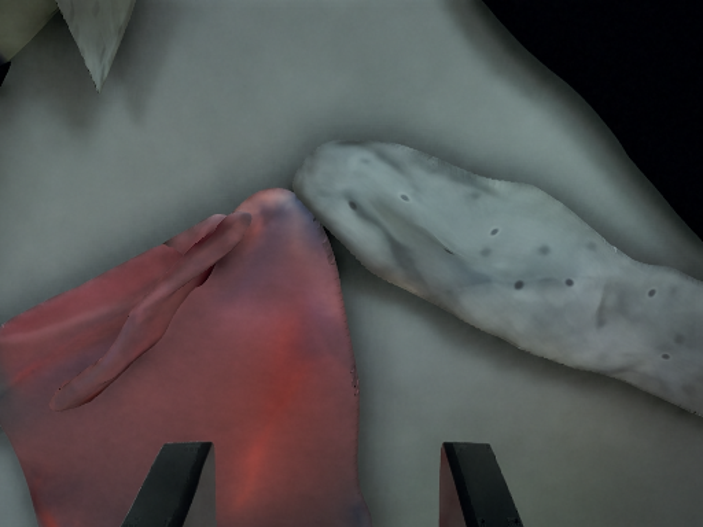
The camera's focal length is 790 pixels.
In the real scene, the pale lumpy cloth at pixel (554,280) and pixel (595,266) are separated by 0.009 m, point to point.
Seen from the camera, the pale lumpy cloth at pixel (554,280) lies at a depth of 0.162 m.
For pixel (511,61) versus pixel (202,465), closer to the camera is pixel (202,465).
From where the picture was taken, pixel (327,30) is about 0.162 m away.
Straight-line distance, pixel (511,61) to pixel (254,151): 0.057 m.
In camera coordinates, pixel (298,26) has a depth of 0.162 m.
